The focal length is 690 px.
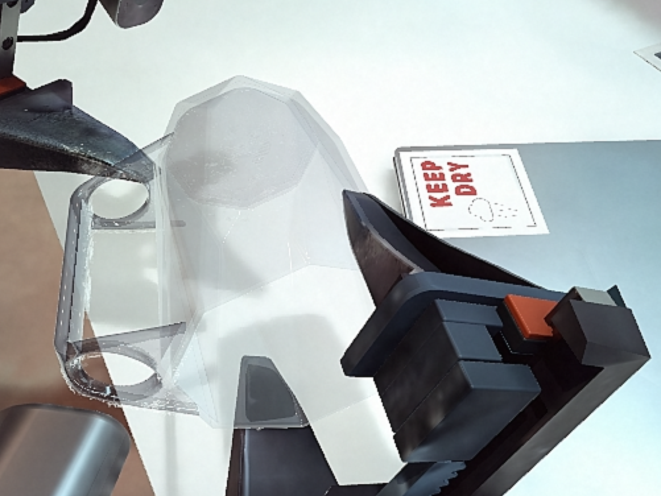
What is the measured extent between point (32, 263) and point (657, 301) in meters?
1.31

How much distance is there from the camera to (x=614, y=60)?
0.65 m

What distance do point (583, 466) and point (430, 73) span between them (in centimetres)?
39.1

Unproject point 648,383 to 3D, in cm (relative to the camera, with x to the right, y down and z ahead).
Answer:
(18.1, 7.7, 38.0)

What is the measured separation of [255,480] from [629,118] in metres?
0.51

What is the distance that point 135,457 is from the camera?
1.17 m

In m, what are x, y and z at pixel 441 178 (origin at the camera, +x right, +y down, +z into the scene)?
(0.081, -0.050, 0.494)

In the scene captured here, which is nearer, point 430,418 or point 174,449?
point 430,418

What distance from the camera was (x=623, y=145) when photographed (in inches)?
20.62

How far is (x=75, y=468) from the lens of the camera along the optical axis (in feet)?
0.35

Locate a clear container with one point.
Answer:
[256, 240]

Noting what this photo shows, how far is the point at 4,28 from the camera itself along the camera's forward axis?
0.28 m

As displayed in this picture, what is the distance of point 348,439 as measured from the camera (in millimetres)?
381

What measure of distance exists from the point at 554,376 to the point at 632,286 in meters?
0.34

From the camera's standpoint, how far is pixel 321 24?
0.68 meters

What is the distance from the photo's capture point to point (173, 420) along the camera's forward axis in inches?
15.28

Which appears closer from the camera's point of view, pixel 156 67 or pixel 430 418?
pixel 430 418

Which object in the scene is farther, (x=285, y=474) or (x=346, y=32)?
(x=346, y=32)
